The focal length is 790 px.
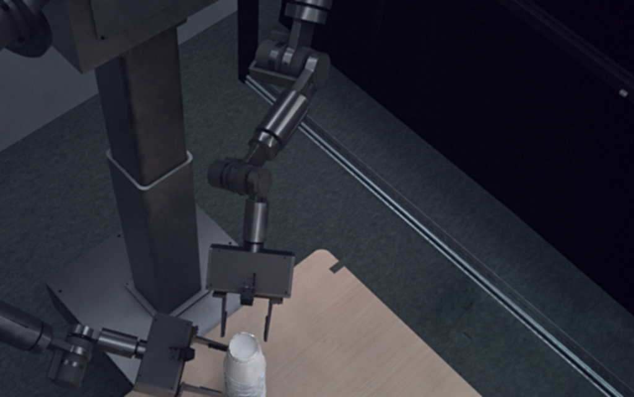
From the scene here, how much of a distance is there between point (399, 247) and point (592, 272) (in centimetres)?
70.0

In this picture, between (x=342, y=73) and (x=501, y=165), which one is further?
(x=342, y=73)

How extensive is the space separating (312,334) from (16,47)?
100.2 cm

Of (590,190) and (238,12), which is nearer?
(590,190)

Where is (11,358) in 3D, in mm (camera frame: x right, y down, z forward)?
(-1021, 535, 2646)

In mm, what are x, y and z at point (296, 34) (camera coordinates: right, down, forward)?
(-44, -345, 1668)

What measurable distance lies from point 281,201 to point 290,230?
13.6 centimetres

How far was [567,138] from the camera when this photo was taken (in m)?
2.610

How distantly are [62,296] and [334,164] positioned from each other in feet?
4.229

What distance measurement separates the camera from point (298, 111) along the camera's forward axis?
1.600 m

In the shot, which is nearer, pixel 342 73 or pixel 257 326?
pixel 257 326

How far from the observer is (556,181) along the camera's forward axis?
2.731 metres

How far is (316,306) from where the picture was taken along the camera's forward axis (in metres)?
2.004

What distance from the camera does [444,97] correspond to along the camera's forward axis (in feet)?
9.561

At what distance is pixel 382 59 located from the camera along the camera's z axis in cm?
309.1

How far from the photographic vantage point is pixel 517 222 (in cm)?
312.3

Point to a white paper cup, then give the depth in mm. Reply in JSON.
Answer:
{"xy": [243, 363], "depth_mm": 1566}

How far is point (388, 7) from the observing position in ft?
9.426
